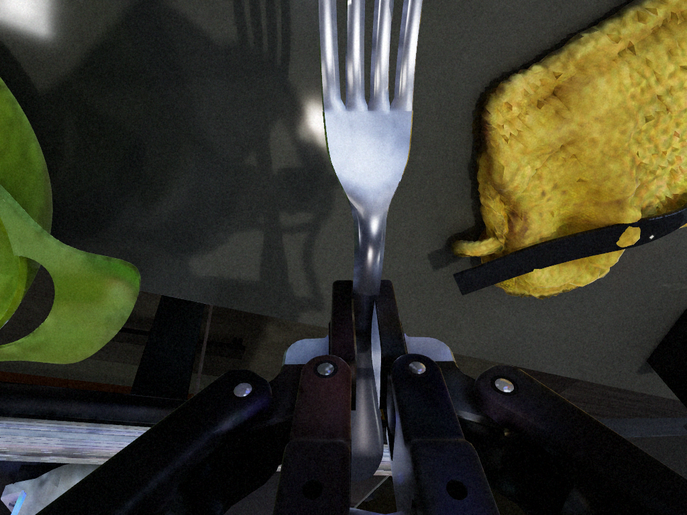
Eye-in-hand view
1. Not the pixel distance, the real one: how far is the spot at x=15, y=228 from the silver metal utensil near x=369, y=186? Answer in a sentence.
The spot at x=15, y=228 and the silver metal utensil near x=369, y=186 are 128 millimetres apart.
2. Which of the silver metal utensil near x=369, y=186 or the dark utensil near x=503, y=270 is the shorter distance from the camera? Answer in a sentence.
Measured from the camera, the closer of the silver metal utensil near x=369, y=186 and the dark utensil near x=503, y=270 is the silver metal utensil.
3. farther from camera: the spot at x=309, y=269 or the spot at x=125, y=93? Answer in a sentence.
Of the spot at x=309, y=269 and the spot at x=125, y=93, the camera is farther from the spot at x=309, y=269.
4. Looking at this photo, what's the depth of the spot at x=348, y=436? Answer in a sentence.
Along the camera's viewing axis, the spot at x=348, y=436 is 74 millimetres out.
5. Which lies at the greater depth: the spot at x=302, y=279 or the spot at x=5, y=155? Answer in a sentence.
Of the two, the spot at x=302, y=279 and the spot at x=5, y=155, the farther is the spot at x=302, y=279.
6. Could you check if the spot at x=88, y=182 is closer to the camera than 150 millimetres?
no
